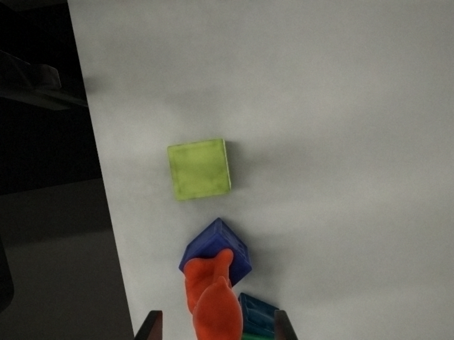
(1) I'm about to grab the light green block near (205, 159). How wide is it?
A. 1.3 in
B. 0.8 in
C. 2.2 in
D. 3.7 in
Solution: C
(2) Work out which of the light green block near (205, 159) and the orange toy near (223, 309) is closer to the camera.
A. the orange toy
B. the light green block
Solution: A
